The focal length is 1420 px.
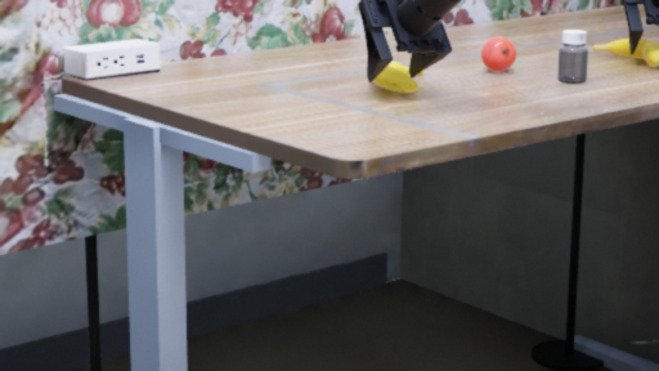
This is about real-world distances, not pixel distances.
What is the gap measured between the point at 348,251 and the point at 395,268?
19.5cm

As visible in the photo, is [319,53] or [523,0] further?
[523,0]

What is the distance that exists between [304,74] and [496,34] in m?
0.573

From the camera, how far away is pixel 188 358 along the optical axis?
3.392 metres

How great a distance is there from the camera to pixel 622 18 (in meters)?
2.950

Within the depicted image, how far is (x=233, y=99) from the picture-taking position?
2092mm

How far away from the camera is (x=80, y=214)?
236.3 centimetres

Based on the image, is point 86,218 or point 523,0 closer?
point 86,218

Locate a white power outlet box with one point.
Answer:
(146, 54)

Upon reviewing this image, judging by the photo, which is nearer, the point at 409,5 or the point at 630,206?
the point at 409,5

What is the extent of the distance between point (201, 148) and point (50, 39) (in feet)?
1.431

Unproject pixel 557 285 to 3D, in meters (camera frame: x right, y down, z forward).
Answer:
(0.567, 0.248, 3.514)

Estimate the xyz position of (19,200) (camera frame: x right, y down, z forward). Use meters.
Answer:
(-0.499, 0.024, 2.281)

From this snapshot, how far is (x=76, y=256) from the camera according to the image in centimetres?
328.5

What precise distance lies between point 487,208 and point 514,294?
0.233 m

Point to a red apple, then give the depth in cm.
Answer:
(505, 56), 230.4 cm

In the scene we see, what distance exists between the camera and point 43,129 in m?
2.269

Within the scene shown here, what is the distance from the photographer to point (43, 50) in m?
2.239

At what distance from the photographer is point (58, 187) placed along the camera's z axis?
2.324 meters

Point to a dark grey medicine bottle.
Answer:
[568,58]
